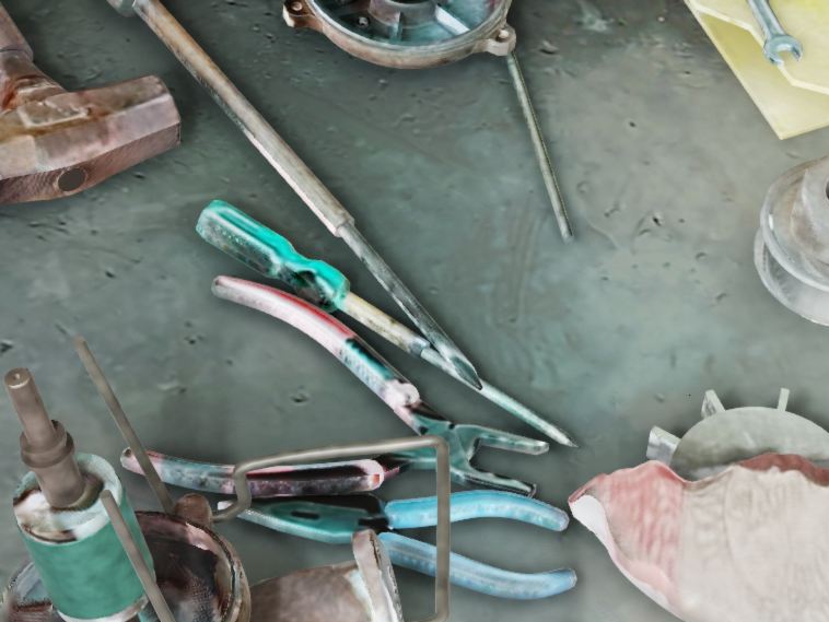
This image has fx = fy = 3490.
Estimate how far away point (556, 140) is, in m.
1.799
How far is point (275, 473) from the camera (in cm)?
162.8
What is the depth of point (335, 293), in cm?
169.6
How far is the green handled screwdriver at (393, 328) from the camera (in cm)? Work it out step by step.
Physical size ≈ 21.8 cm
Opposite edges: (201, 212), (573, 438)
Size in the image = √((573 − 201)² + (438 − 212)²) = 435 px
Distance = focal length × physical size ÷ size in the image = 3490 × 21.8 ÷ 435 = 174.9 cm
